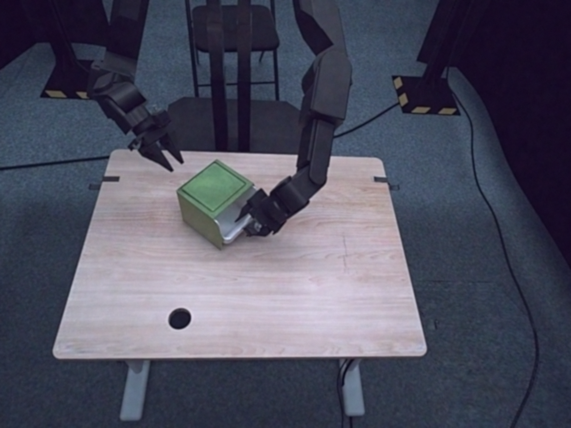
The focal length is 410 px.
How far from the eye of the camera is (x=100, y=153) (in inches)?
78.38

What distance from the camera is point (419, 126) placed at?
2.30 metres

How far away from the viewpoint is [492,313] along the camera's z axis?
1.66 meters

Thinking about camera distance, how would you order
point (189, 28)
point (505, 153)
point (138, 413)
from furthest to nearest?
point (505, 153) > point (189, 28) > point (138, 413)

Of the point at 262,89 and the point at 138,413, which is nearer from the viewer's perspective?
the point at 138,413

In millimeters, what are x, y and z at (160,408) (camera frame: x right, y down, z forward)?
(-412, 644, 1355)

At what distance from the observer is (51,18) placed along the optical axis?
83.33 inches

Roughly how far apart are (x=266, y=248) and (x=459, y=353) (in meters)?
0.97

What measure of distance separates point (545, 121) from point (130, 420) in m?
2.12

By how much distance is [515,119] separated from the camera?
7.009 feet

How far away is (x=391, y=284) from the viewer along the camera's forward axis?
3.291ft

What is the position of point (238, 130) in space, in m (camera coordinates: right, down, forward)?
(-0.187, -0.333, 1.639)

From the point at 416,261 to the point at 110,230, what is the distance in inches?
49.73

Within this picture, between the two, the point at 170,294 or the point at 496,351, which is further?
the point at 496,351

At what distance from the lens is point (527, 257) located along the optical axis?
1.83 m

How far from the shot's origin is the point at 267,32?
6.283 feet

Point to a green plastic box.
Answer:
(217, 184)

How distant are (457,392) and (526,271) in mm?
668
